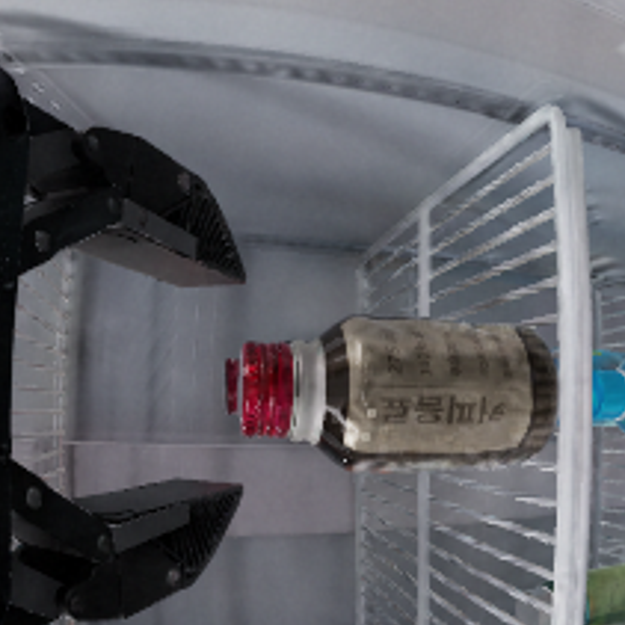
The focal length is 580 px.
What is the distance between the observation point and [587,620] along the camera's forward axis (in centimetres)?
37.0

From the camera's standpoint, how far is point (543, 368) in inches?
8.75

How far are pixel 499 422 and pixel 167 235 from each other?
146mm

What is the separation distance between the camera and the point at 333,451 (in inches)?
8.53

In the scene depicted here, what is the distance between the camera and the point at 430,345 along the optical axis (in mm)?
218

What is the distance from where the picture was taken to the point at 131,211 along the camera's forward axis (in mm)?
128

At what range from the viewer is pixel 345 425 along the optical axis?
0.682ft

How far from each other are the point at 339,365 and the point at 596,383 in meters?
0.184

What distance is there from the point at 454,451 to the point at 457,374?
31 millimetres

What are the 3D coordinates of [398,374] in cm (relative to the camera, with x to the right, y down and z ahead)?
(3.1, 2.3, 20.7)

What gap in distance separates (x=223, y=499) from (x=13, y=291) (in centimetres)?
11.4

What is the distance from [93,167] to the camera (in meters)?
0.118

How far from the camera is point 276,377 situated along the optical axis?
0.692ft

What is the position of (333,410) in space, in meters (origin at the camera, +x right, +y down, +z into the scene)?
(0.007, 0.036, 0.210)

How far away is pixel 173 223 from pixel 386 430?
0.355 ft

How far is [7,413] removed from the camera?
0.245 ft

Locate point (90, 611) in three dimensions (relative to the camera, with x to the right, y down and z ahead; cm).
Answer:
(-5.0, 6.1, 10.5)
